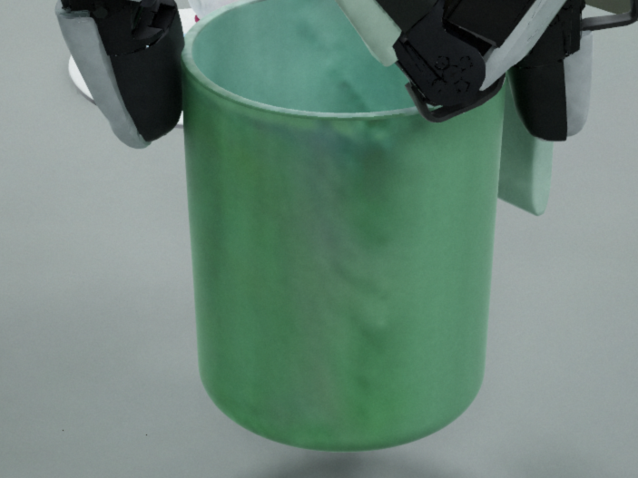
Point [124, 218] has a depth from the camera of 886 mm.
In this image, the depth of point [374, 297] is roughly 662 mm.
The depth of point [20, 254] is 863 mm.
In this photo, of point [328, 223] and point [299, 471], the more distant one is point [299, 471].
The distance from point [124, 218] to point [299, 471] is 167 mm.
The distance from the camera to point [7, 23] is 1032 mm.
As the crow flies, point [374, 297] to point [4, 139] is 310 mm.
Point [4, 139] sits 939 mm from the camera.
